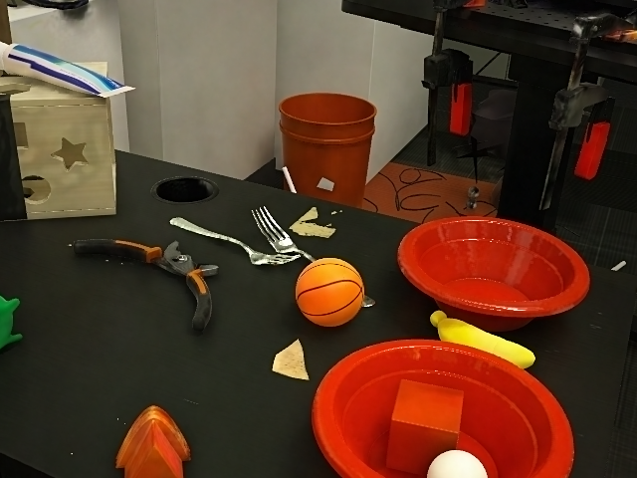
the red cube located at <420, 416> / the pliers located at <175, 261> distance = 33.5 cm
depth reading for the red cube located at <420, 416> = 52.1 cm
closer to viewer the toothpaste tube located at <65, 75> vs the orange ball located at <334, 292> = the orange ball
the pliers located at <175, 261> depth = 75.9 cm
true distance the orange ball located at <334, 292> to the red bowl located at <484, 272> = 19.9 cm
